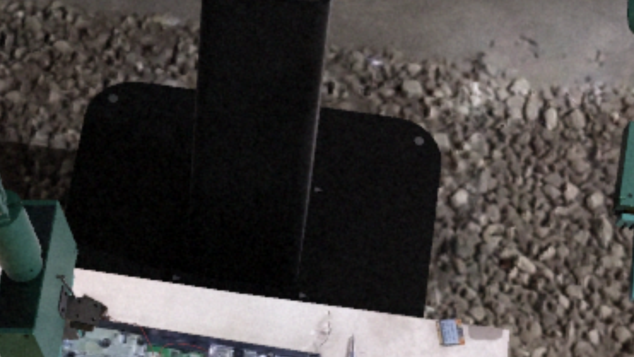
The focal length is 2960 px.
(1) What's the camera's distance to the surface at <207, 265>, in meters?
Solution: 3.66
(2) Please tell me the depth of the surface at <397, 149> as seen from the camera. (in meters)
Solution: 3.82
(3) Length of the straight line joining the surface at <246, 195> and the surface at <129, 159>, in meters?
Solution: 0.31
(4) The surface at <130, 130> and the surface at <241, 70>: which one is nearer to the camera?
Solution: surface at <241, 70>
(5) What is the distance between the camera and the surface at <246, 195>, in meters?
Solution: 3.52
(6) How much is the distance from the surface at <130, 130> to the surface at <241, 70>, in meters?
Solution: 0.53
